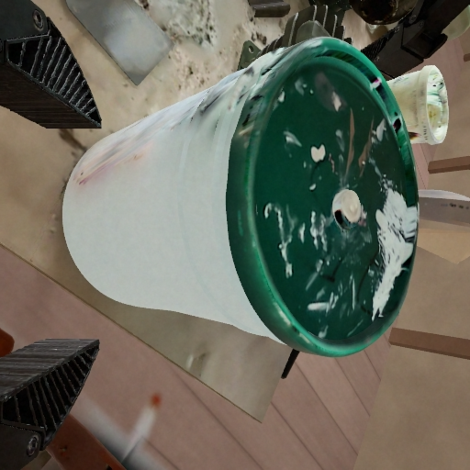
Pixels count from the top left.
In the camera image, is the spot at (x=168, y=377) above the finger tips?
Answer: No.
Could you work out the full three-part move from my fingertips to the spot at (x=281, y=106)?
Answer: 91mm right; 63mm up; 21mm forward.
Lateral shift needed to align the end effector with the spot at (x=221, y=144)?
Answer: 61mm right.
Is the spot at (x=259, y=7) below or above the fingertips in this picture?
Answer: Above.
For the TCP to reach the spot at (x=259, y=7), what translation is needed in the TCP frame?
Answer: 61mm right; 289mm up; 321mm forward.
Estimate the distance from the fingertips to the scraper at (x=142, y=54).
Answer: About 277mm.
